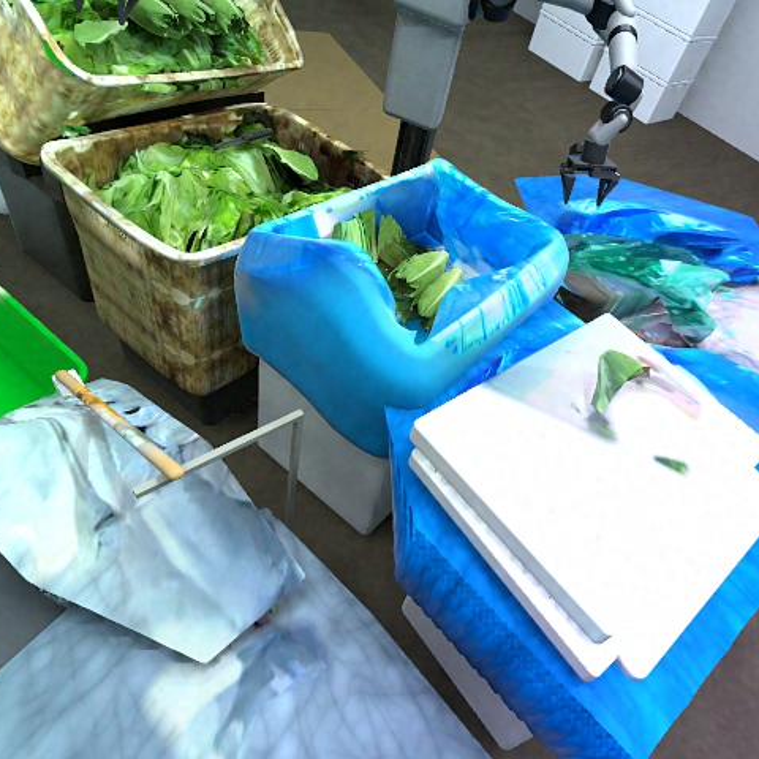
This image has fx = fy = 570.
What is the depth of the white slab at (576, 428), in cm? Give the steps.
Actual size ≈ 41.7 cm
Edges: (517, 363), (686, 549)
Apparent size = √((686 − 517)² + (549 − 363)²) = 251 px
Depth = focal length × actual size ÷ apparent size = 570 × 41.7 ÷ 251 = 94.7 cm
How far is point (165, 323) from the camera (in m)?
1.267
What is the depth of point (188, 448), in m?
1.144
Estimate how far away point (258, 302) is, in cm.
112.1
